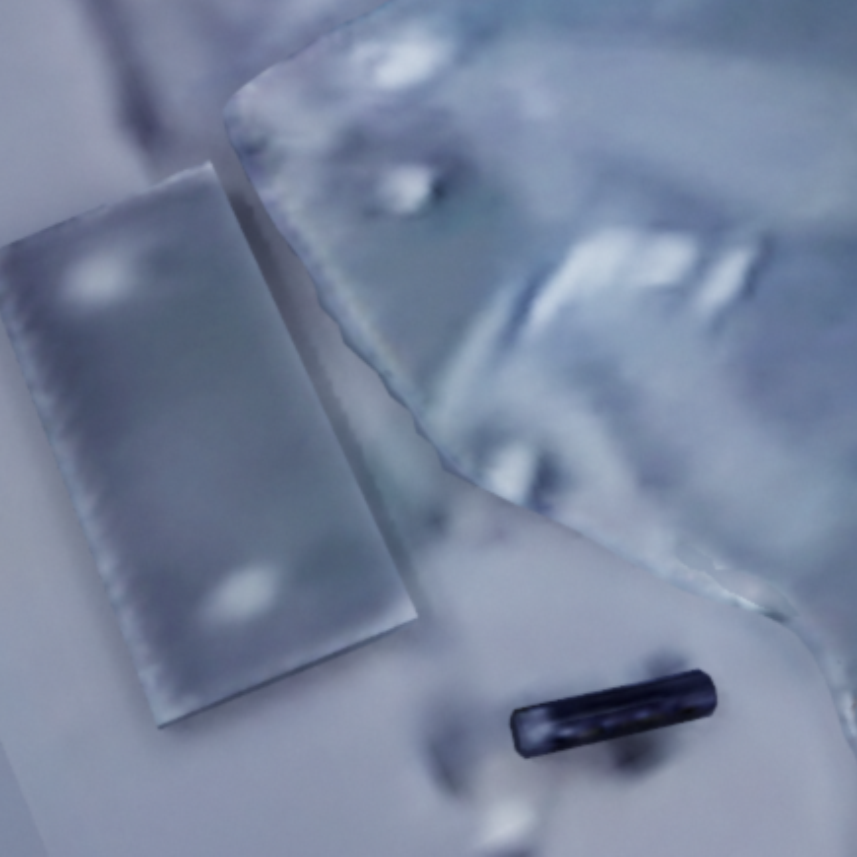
Estimate the physical length of the small dark rod from the picture. (in cm)
2.4 cm
